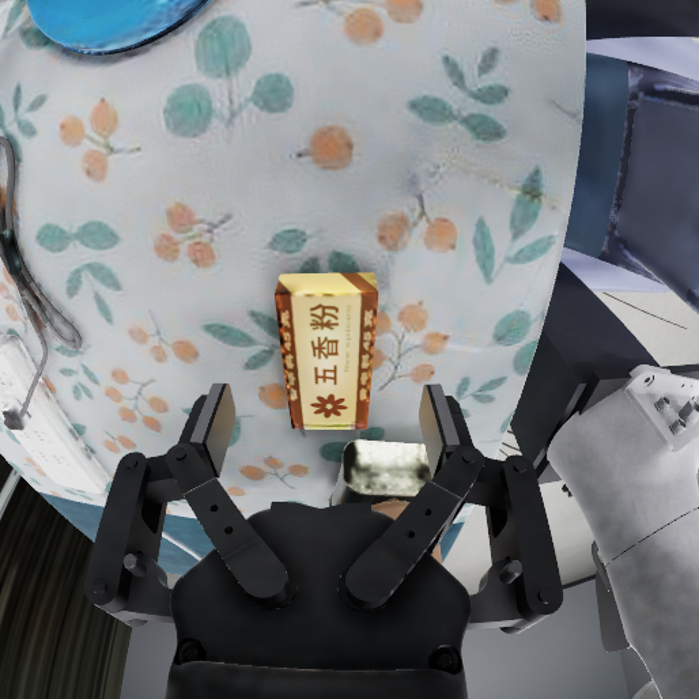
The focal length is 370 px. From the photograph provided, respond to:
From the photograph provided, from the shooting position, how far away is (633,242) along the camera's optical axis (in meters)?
0.306

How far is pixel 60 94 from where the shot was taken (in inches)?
5.05

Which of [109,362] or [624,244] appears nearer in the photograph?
[109,362]

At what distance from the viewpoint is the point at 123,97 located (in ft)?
0.456

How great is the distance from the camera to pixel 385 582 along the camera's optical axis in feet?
0.252

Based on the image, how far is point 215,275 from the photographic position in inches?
8.40

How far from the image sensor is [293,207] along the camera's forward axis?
19.0cm

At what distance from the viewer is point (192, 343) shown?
246 millimetres

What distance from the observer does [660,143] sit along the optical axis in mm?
226

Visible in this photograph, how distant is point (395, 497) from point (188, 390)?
0.614 feet

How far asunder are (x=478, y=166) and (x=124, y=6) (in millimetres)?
203

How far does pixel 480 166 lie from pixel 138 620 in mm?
252

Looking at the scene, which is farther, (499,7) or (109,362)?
(109,362)

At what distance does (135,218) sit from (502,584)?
0.250 meters

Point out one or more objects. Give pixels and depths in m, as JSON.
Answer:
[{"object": "white power strip", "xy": [64, 452], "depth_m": 0.294}]

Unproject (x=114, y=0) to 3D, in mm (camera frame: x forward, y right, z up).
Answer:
(87, -108, 162)

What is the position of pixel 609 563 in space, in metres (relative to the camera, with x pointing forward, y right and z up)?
(0.225, 0.229, -0.189)
